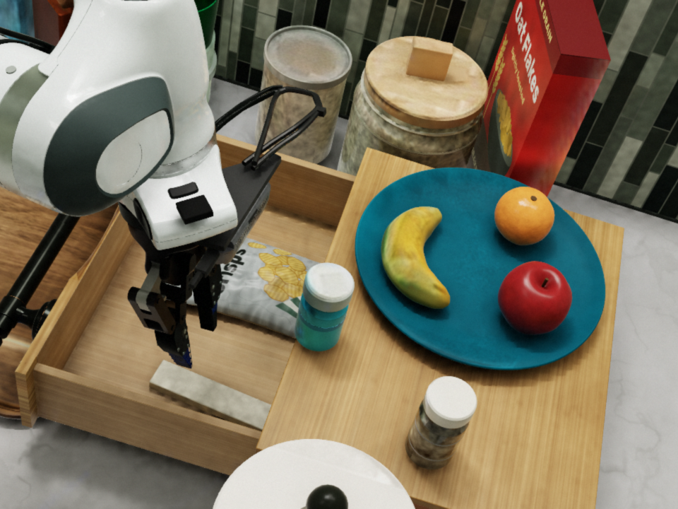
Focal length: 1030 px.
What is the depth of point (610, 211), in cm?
136.8
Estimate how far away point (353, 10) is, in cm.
125.4
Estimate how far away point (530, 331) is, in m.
0.986
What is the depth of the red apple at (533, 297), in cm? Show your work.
Actual span ~ 6.9 cm
Opposite edges: (514, 268), (555, 328)
Apparent span = sqrt((555 - 514)**2 + (328 - 268)**2) = 73 px
Distance from the camera = focal length * actual span / apparent span = 1030 * 6.9 / 73 = 97.4 cm
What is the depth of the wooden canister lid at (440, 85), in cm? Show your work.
Actual span ~ 14.3 cm
Opposite edges: (365, 67), (486, 97)
Apparent span = sqrt((486 - 365)**2 + (97 - 67)**2) = 125 px
Distance from the camera = focal length * actual span / apparent span = 1030 * 14.3 / 125 = 117.8 cm
